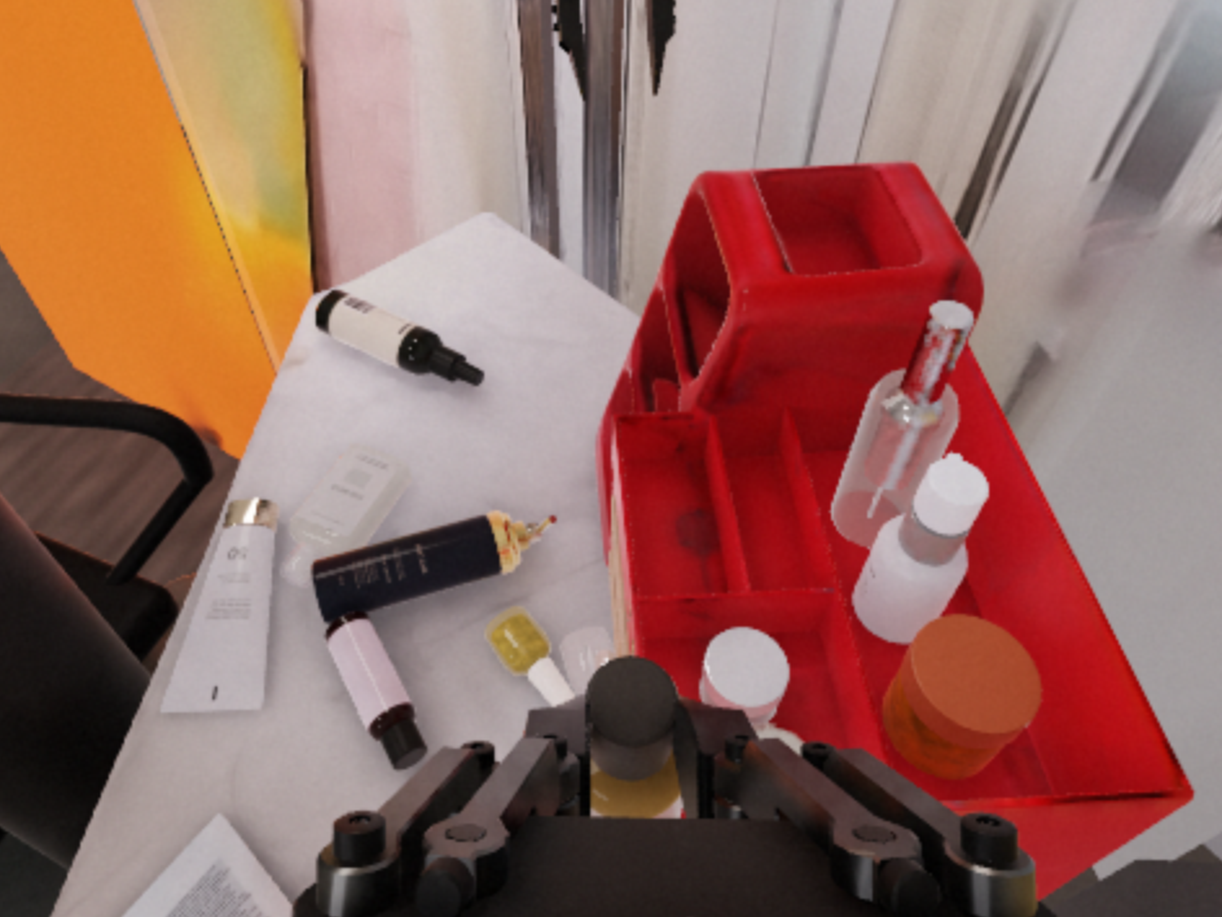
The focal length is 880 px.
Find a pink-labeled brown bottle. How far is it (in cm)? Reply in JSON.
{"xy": [345, 638], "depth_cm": 54.1}
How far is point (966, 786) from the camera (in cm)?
36.5
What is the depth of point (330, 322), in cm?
73.6
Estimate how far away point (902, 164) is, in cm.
48.1
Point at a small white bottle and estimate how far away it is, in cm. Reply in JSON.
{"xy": [915, 591], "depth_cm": 37.5}
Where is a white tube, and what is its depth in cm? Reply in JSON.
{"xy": [213, 656], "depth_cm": 55.4}
